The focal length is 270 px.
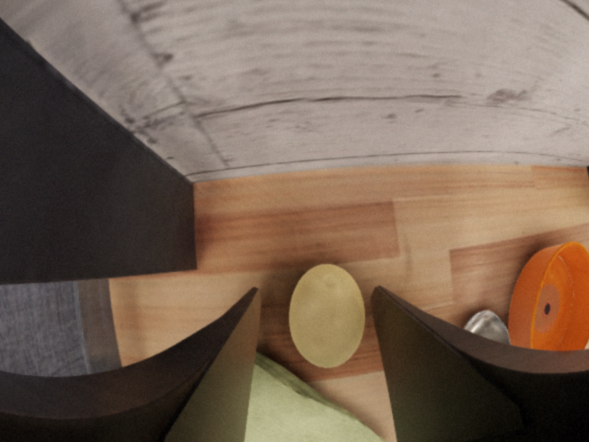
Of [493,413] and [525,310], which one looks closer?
[493,413]

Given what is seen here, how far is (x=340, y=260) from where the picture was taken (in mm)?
132

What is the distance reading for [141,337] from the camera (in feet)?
0.41

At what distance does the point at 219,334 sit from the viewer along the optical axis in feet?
0.22

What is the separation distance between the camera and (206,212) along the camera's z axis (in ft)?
0.44

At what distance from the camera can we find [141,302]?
12.8 centimetres

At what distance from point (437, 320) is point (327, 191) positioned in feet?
0.28

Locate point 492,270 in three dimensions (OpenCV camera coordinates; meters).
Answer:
(0.118, 0.029, 0.131)

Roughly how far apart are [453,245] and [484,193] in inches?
1.62

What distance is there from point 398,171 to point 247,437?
6.47 inches

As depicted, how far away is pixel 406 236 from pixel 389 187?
0.03 metres

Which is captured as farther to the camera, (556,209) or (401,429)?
(556,209)

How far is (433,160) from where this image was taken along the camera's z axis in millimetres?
139

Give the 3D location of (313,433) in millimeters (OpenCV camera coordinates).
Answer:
(10, 109, 110)

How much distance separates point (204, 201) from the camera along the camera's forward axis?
136 mm

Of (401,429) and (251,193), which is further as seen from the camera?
(251,193)

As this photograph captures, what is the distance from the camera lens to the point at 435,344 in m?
0.06
